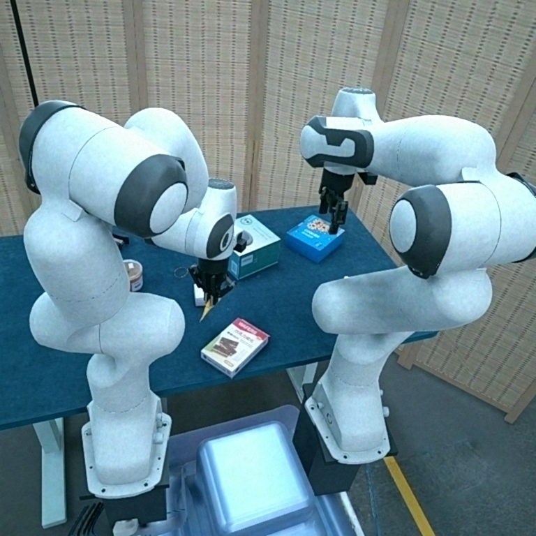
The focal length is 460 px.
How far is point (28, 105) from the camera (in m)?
1.707
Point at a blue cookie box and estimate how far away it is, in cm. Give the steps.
Pixel: (313, 237)
Edges: (293, 228), (334, 248)
Size in pixels = √((334 − 293)² + (248 − 228)²) = 46 px
Real size ≈ 15.9 cm
Distance = focal length × real size ÷ size in pixels = 460 × 15.9 ÷ 46 = 159.0 cm
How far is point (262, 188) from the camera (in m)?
2.151
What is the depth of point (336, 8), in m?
1.592
